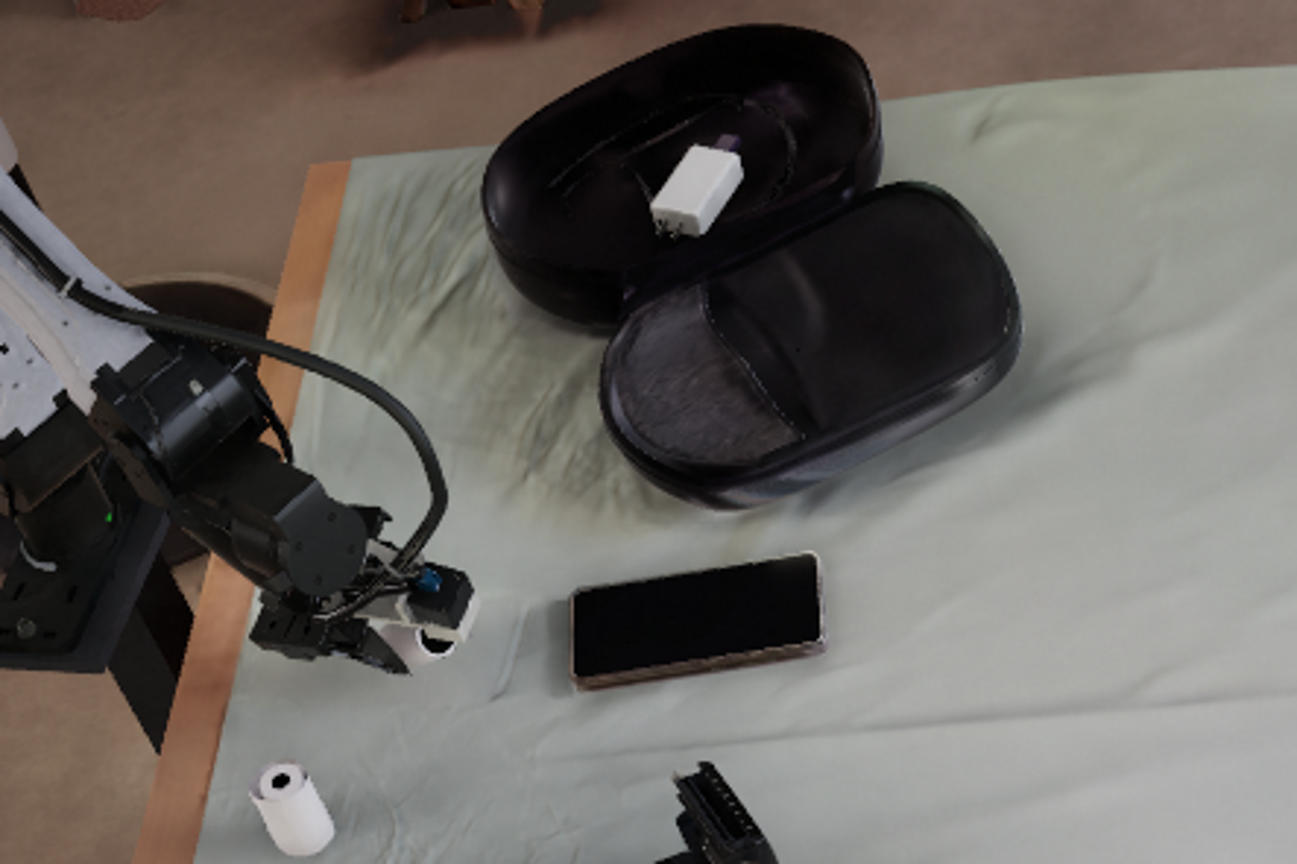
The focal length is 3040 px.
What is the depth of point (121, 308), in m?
1.748
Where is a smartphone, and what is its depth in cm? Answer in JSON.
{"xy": [639, 648], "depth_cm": 194.4}
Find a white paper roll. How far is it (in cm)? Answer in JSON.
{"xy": [282, 806], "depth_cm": 185.8}
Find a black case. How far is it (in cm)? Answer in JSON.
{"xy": [806, 355], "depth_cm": 207.6}
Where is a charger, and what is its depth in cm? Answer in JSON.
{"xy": [677, 203], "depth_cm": 219.9}
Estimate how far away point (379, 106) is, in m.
3.193
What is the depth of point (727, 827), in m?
1.727
